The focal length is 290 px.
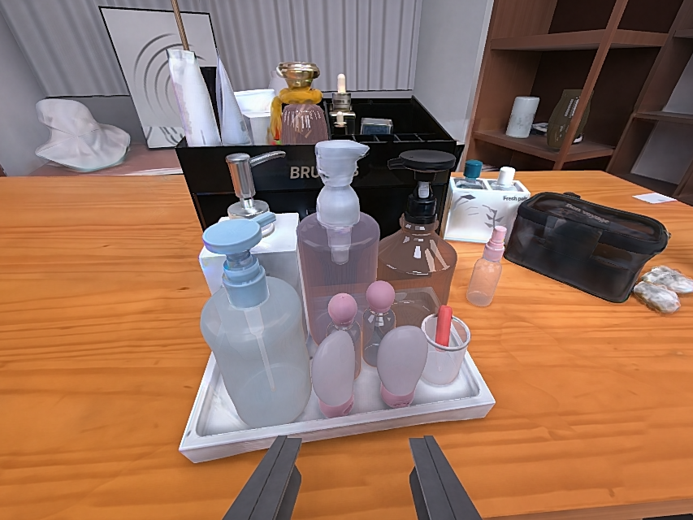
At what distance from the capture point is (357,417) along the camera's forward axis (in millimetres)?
236

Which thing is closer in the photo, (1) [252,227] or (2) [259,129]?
(1) [252,227]

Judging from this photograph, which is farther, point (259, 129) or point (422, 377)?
point (259, 129)

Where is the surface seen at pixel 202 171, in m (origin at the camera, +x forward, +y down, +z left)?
(0.319, -0.096, 0.152)

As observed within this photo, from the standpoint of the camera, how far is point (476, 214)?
48.4 cm

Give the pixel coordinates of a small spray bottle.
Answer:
[482, 295]

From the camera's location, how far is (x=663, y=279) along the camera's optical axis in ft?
1.268

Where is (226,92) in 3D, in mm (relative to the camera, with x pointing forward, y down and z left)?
(280, -159, 112)

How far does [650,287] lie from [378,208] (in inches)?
15.18

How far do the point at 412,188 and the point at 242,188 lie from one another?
0.203 meters

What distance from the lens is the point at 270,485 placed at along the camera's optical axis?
113mm

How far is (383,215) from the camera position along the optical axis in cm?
36.6

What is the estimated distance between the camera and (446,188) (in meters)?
0.352

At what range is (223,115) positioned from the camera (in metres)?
0.296

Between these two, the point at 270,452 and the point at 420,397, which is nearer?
the point at 270,452

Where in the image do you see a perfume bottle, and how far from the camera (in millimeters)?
(296, 123), 307 millimeters

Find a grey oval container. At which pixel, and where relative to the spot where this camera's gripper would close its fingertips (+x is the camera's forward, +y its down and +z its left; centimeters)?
(408, 357), offset (7.4, -2.4, -4.3)

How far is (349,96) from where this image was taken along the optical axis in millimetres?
411

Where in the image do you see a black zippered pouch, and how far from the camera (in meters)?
(613, 256), 0.356 meters

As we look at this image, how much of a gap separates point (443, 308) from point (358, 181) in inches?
6.81

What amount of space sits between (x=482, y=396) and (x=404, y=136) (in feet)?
1.011
